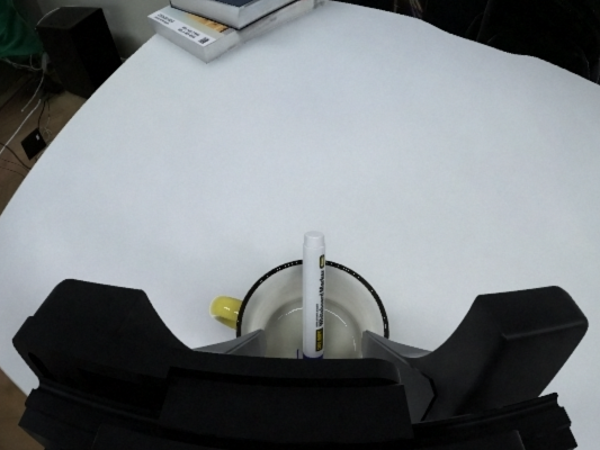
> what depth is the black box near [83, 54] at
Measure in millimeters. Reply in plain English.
Roughly 1185 mm from the viewpoint.
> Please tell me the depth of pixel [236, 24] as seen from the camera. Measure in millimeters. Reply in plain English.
Depth: 461 mm.
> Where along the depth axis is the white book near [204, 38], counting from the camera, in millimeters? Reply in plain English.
It's about 461 mm away.
